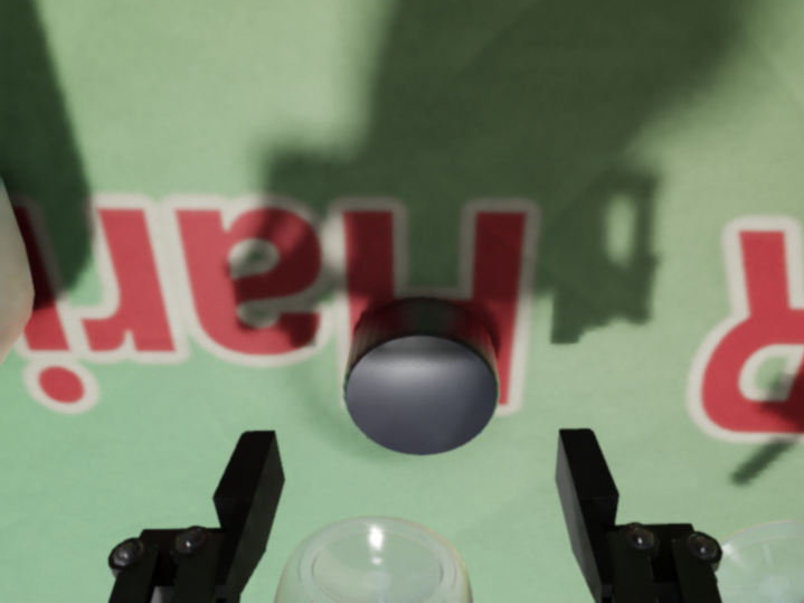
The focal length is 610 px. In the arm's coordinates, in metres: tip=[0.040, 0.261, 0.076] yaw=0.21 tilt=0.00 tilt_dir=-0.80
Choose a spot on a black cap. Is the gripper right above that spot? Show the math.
Black cap: pixel (393, 383)
Where the gripper would land: (419, 401)
Error right in the picture ≈ -0.006 m
Error up in the picture ≈ 0.005 m
Picture right, in the arm's axes = (cos(yaw), sin(yaw)) = (cos(0.21), sin(0.21)) = (0.978, 0.208)
Picture up, in the arm's axes = (-sin(yaw), cos(yaw)) = (-0.208, 0.978)
Move = error right × picture right + error up × picture up = -0.006 × (0.978, 0.208) + 0.005 × (-0.208, 0.978) = (-0.007, 0.004) m
Target = tip + move = (0.040, 0.261) + (-0.007, 0.004) = (0.033, 0.265) m
Length of the move = √((-0.007)² + 0.004²) = 0.008 m
Lined up (within 0.02 m)? 0.008 < 0.02, so yes
